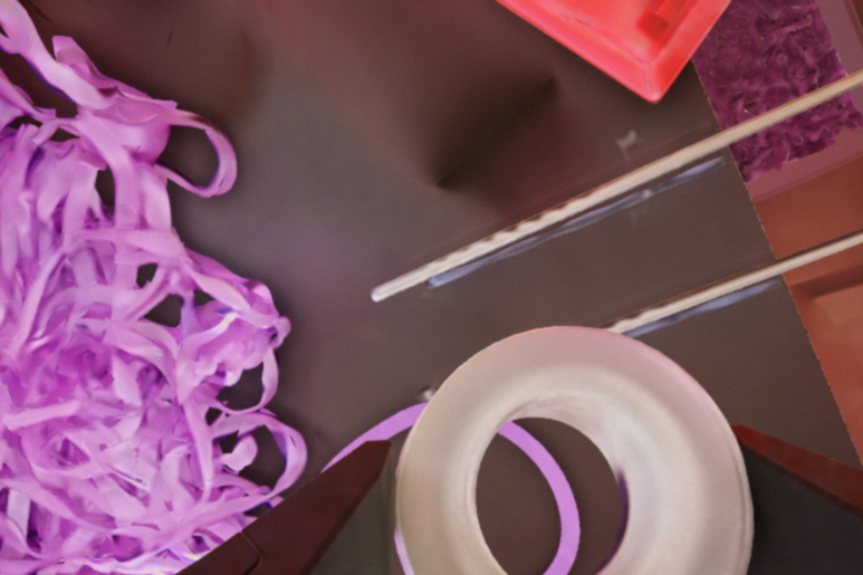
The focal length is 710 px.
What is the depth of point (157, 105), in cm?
29.5
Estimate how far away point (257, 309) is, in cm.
29.1
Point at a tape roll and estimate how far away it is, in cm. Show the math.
Pixel: (658, 553)
Endpoints: (396, 484), (749, 484)
Apparent size = 749 − 396 = 353 px
Actual size ≈ 4.8 cm
Distance = focal length × actual size ÷ apparent size = 710 × 4.8 ÷ 353 = 9.7 cm
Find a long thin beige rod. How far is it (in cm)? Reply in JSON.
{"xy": [721, 139], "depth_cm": 23.6}
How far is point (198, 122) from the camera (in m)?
0.294
